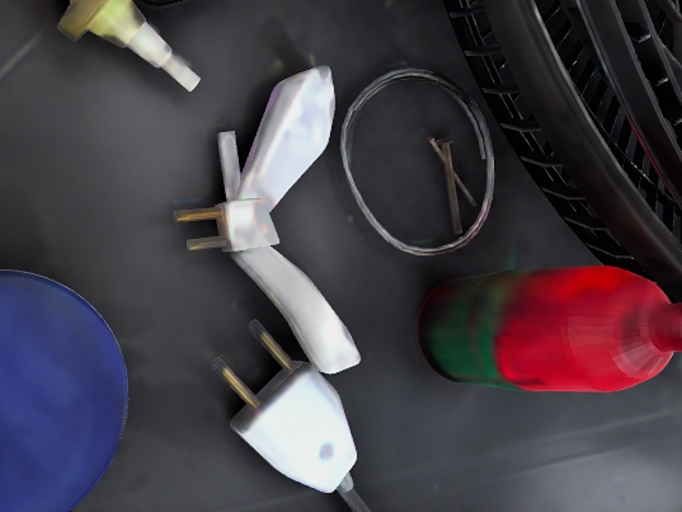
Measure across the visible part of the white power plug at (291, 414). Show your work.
Actual span ≈ 3.4 cm
Opposite edges: (256, 451), (326, 379)
Apparent span = sqrt((326 - 256)^2 + (451 - 379)^2) = 100 px
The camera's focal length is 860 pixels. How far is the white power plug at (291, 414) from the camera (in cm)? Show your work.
Distance from the camera = focal length * actual span / apparent span = 860 * 3.4 / 100 = 29.2 cm
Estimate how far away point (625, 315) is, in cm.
25.3
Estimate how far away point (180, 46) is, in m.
0.295
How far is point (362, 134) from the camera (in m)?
0.325
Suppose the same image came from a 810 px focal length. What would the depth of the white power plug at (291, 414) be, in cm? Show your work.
Distance from the camera = focal length * actual span / apparent span = 810 * 3.4 / 100 = 27.5 cm
